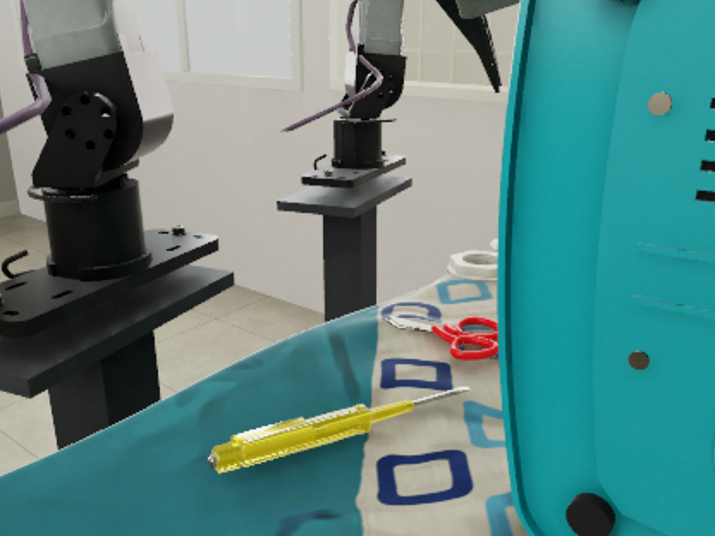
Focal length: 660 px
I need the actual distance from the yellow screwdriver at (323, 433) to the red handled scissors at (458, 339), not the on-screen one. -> Approximately 13.7 centimeters.
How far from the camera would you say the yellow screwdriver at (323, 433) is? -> Approximately 30.5 centimeters.
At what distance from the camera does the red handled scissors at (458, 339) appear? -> Approximately 41.2 centimeters.
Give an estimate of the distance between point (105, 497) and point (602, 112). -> Approximately 24.6 centimeters.
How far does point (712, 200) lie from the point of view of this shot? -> Approximately 17.9 centimeters.
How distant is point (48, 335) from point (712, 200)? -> Approximately 39.3 centimeters.
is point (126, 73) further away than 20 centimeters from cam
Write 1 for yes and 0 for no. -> 1
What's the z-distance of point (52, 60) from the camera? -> Approximately 39.7 centimeters.
